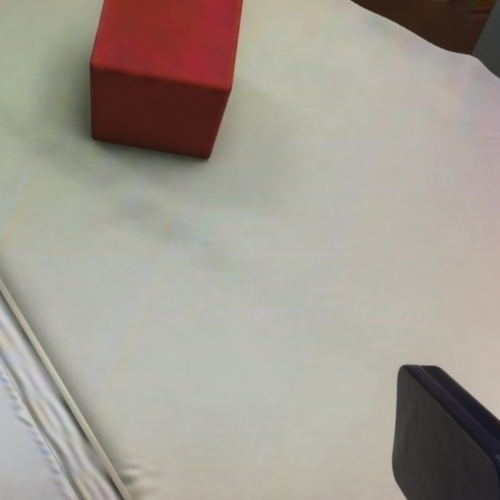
what's the forward distance to the spot at pixel (234, 218) from the fingertips along the gripper's pointing direction
The spot at pixel (234, 218) is 138 mm ahead.
what's the forward distance to the spot at pixel (28, 401) from the fingertips along the gripper's pointing direction
The spot at pixel (28, 401) is 80 mm ahead.
what's the forward distance to the spot at pixel (466, 32) from the fingertips along the gripper's pointing direction
The spot at pixel (466, 32) is 238 mm ahead.
For a straight-on approach to the spot at pixel (466, 32), what lateral and vertical repositioning does the gripper need first?
Adjust 162 mm to the right and 99 mm up.
Determine the lateral and vertical displacement of the end effector required to align it with the spot at pixel (28, 401) in the gripper frame.
Approximately 43 mm to the left and 38 mm down.
how far to strafe and how far to raise or lower to aim at the spot at pixel (234, 218)
31 mm to the right and 14 mm up should do it.
